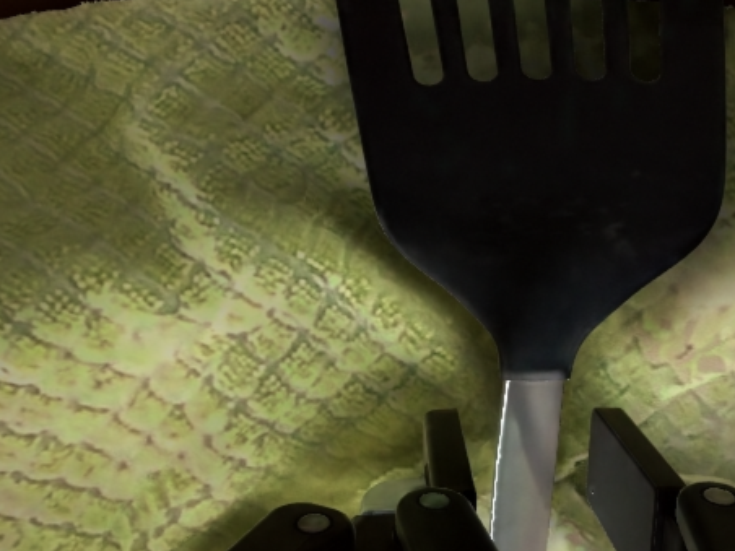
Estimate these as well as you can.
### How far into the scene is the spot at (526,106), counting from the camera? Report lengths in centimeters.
14.8 cm from the camera.

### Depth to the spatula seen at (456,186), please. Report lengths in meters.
The depth is 0.143 m.

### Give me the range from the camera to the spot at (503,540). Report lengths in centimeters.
Depth: 19.1 cm.

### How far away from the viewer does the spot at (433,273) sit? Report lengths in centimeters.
Roughly 14.7 cm from the viewpoint.

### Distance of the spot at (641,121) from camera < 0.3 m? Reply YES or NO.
YES.

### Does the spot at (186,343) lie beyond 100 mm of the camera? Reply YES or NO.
YES.

